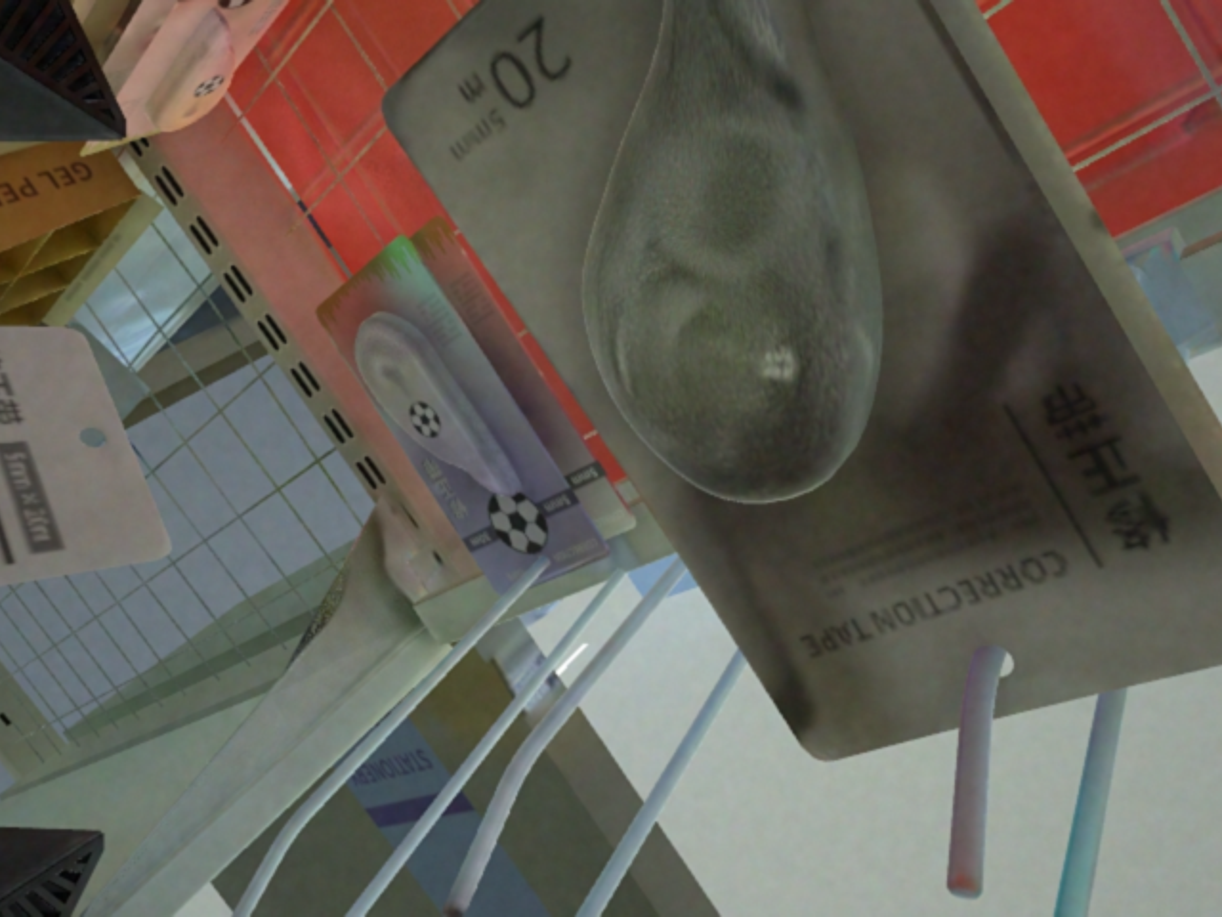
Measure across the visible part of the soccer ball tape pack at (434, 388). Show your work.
Physical size ≈ 16.1 cm
Edges: (358, 271), (557, 576)
Apparent size = √((557 − 358)² + (576 − 271)²) = 364 px
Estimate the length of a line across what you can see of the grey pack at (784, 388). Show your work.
Physical size ≈ 9.1 cm
Edges: (635, 488), (1052, 210)
Apparent size = √((1052 − 635)² + (488 − 210)²) = 501 px
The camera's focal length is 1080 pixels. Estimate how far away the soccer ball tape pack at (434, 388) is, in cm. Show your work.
Distance = focal length × physical size ÷ apparent size = 1080 × 16.1 ÷ 364 = 47.8 cm
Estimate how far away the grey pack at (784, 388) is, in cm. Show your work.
Distance = focal length × physical size ÷ apparent size = 1080 × 9.1 ÷ 501 = 19.6 cm
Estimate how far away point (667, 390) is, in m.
0.191
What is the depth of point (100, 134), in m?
0.161
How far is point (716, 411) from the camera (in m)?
0.188
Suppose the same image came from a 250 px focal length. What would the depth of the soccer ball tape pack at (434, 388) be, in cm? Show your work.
Distance = focal length × physical size ÷ apparent size = 250 × 16.1 ÷ 364 = 11.1 cm
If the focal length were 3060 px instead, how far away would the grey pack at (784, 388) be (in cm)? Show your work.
Distance = focal length × physical size ÷ apparent size = 3060 × 9.1 ÷ 501 = 55.6 cm
